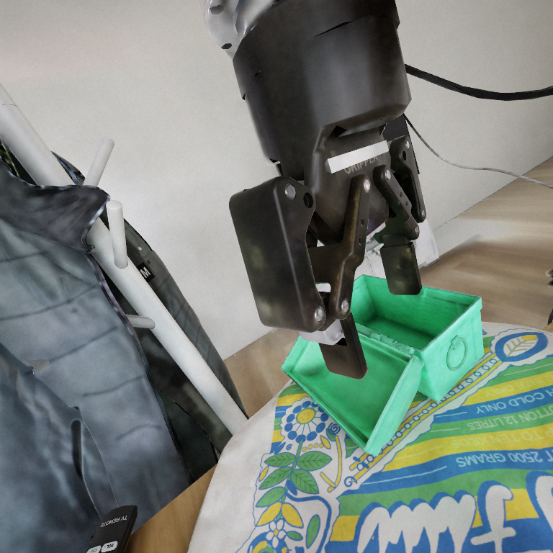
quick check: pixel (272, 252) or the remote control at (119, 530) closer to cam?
pixel (272, 252)
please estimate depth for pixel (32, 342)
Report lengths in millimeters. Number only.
312
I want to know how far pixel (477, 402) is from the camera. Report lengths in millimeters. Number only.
221
